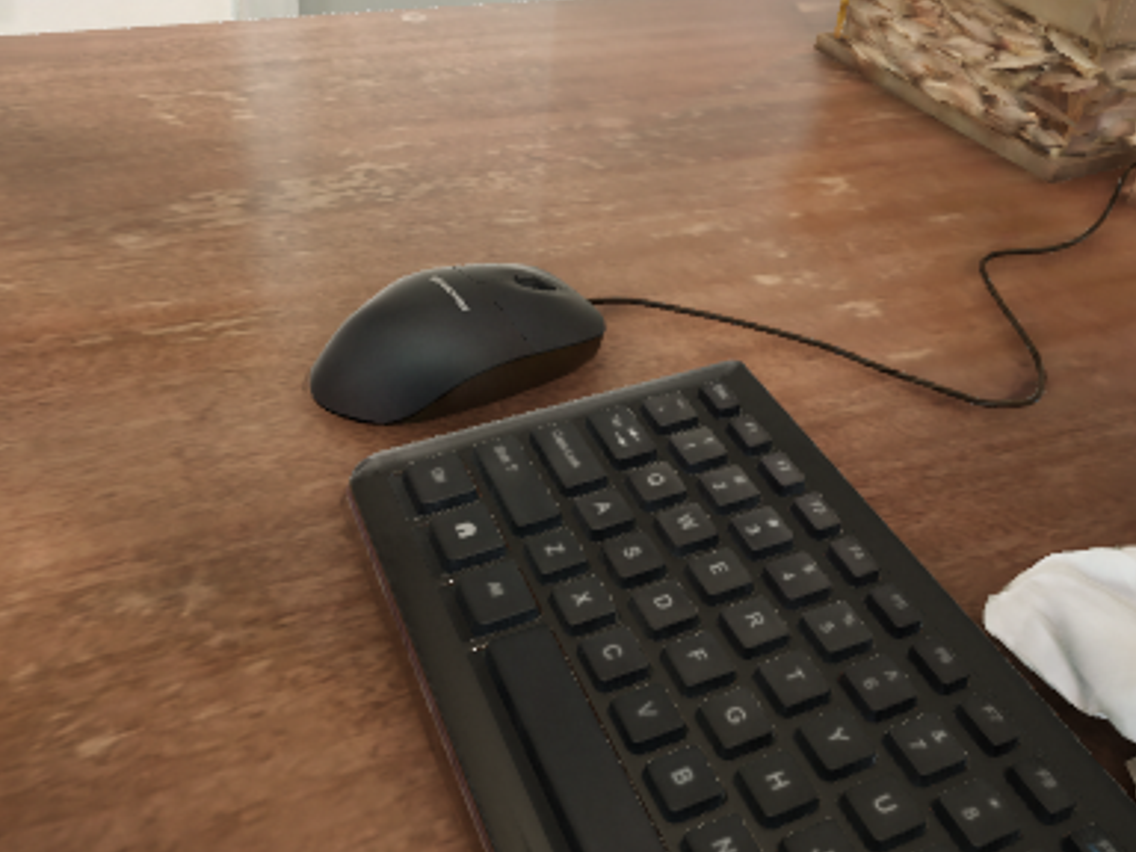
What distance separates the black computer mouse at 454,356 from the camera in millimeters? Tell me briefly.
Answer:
Depth: 375 mm.
